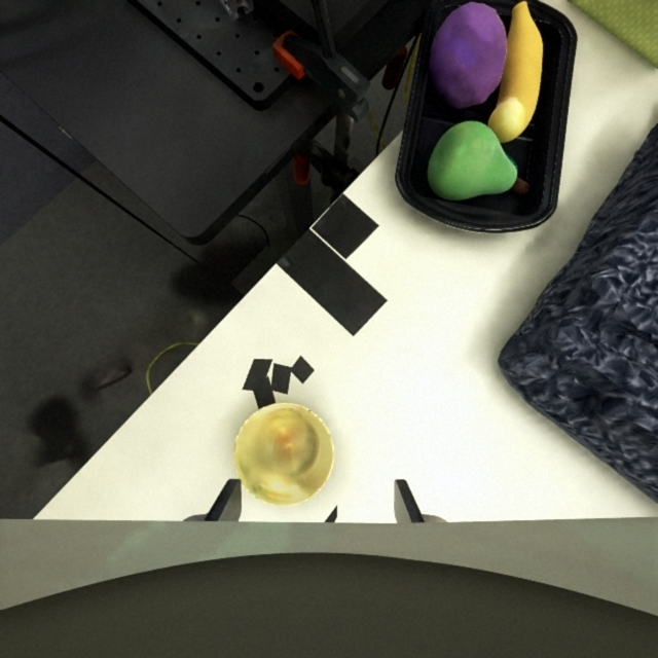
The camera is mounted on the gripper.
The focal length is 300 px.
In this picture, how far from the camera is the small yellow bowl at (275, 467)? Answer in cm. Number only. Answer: 26.9
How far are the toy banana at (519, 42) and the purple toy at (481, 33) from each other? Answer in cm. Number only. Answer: 6.0
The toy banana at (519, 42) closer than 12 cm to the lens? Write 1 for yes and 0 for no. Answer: 0
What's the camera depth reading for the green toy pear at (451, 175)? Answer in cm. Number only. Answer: 25.7
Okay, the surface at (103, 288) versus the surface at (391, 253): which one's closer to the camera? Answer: surface at (391, 253)
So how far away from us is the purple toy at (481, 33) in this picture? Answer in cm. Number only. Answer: 25.7
